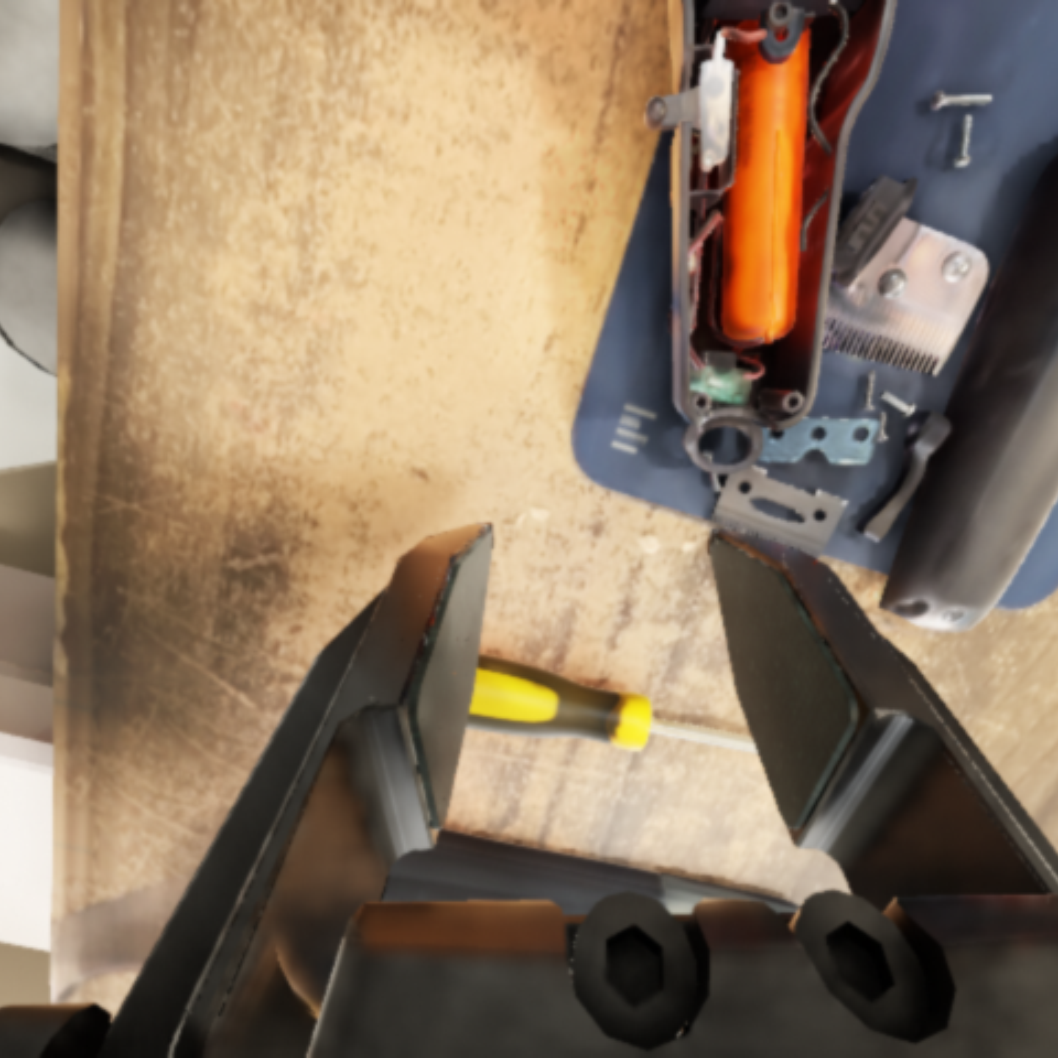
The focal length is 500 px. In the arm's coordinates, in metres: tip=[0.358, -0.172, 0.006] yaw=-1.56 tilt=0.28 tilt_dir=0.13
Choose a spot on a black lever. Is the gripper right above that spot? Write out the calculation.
Black lever: at (918, 446)
Spot straight below the gripper: (594, 475)
Gap right in the picture ~ 0.100 m
Gap up in the picture ~ 0.015 m
Picture right, in the arm's axes = (cos(yaw), sin(yaw)) = (cos(-1.56), sin(-1.56)) = (0.011, -1.000)
Picture up, in the arm's axes = (-sin(yaw), cos(yaw)) = (1.000, 0.011)
Move = gap right * picture right + gap up * picture up = 0.100 * (0.011, -1.000) + 0.015 * (1.000, 0.011) = (0.016, -0.100) m
Target = tip + move = (0.358, -0.172) + (0.016, -0.100) = (0.374, -0.272) m
Distance to move = sqrt(0.016**2 + (-0.100)**2) = 0.101 m
Lined up (within 0.02 m)? 0.101 >= 0.02, so no
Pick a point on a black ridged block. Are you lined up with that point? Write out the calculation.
Black ridged block: at (854, 250)
Spot straight below the gripper: (594, 475)
Gap right in the picture ~ 0.068 m
Gap up in the picture ~ 0.067 m
Picture right, in the arm's axes = (cos(yaw), sin(yaw)) = (cos(-1.56), sin(-1.56)) = (0.011, -1.000)
Picture up, in the arm's axes = (-sin(yaw), cos(yaw)) = (1.000, 0.011)
Move = gap right * picture right + gap up * picture up = 0.068 * (0.011, -1.000) + 0.067 * (1.000, 0.011) = (0.068, -0.067) m
Target = tip + move = (0.358, -0.172) + (0.068, -0.067) = (0.426, -0.239) m
Distance to move = sqrt(0.068**2 + (-0.067)**2) = 0.095 m
Lined up (within 0.02 m)? 0.095 >= 0.02, so no
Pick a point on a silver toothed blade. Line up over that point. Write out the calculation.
Silver toothed blade: at (860, 311)
Spot straight below the gripper: (594, 475)
Gap right in the picture ~ 0.077 m
Gap up in the picture ~ 0.053 m
Picture right, in the arm's axes = (cos(yaw), sin(yaw)) = (cos(-1.56), sin(-1.56)) = (0.011, -1.000)
Picture up, in the arm's axes = (-sin(yaw), cos(yaw)) = (1.000, 0.011)
Move = gap right * picture right + gap up * picture up = 0.077 * (0.011, -1.000) + 0.053 * (1.000, 0.011) = (0.054, -0.076) m
Target = tip + move = (0.358, -0.172) + (0.054, -0.076) = (0.412, -0.248) m
Distance to move = sqrt(0.054**2 + (-0.076)**2) = 0.093 m
Already lined up (within 0.02 m)? 0.093 >= 0.02, so no
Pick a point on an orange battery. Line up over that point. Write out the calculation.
Orange battery: at (750, 230)
Spot straight below the gripper: (594, 475)
Gap right in the picture ~ 0.035 m
Gap up in the picture ~ 0.068 m
Picture right, in the arm's axes = (cos(yaw), sin(yaw)) = (cos(-1.56), sin(-1.56)) = (0.011, -1.000)
Picture up, in the arm's axes = (-sin(yaw), cos(yaw)) = (1.000, 0.011)
Move = gap right * picture right + gap up * picture up = 0.035 * (0.011, -1.000) + 0.068 * (1.000, 0.011) = (0.068, -0.034) m
Target = tip + move = (0.358, -0.172) + (0.068, -0.034) = (0.426, -0.206) m
Distance to move = sqrt(0.068**2 + (-0.034)**2) = 0.076 m
Already lined up (within 0.02 m)? 0.076 >= 0.02, so no
